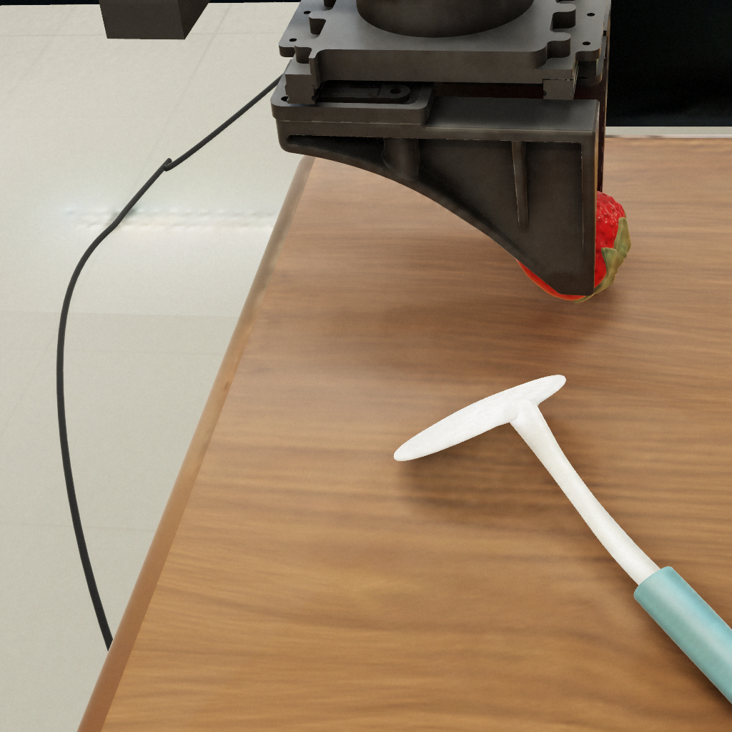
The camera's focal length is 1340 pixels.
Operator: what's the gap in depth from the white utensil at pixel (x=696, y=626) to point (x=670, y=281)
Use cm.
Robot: 14.9 cm
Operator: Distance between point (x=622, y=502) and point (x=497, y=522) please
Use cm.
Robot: 4.0 cm
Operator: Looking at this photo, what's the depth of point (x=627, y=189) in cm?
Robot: 55.7 cm
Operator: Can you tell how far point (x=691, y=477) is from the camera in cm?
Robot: 42.3 cm
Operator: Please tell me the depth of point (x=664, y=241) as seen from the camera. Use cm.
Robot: 52.6 cm
